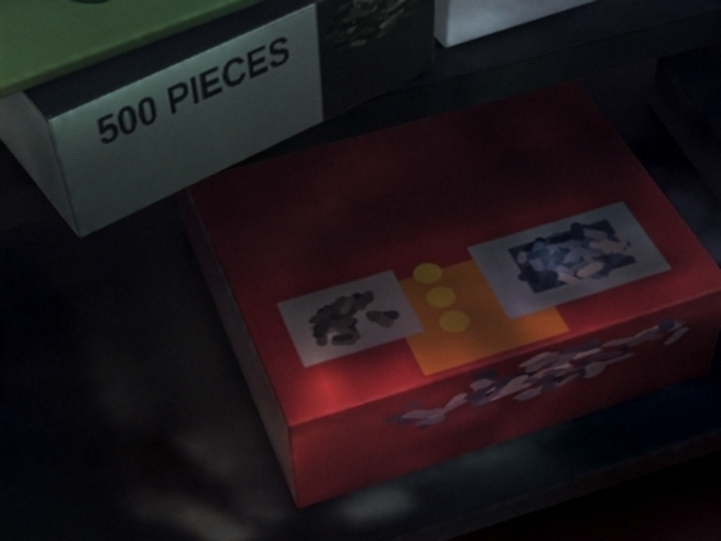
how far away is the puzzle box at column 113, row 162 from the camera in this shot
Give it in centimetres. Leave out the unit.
46.8

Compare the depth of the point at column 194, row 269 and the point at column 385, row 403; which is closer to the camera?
point at column 385, row 403

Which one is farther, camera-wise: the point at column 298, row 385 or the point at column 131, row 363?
point at column 131, row 363

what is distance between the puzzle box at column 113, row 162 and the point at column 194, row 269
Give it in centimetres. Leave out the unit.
27.5

